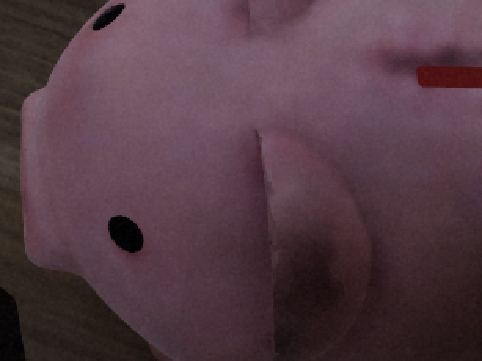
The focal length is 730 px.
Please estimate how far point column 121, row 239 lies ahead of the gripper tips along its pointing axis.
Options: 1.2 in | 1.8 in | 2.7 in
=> 1.8 in
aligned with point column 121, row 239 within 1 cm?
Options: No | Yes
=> No
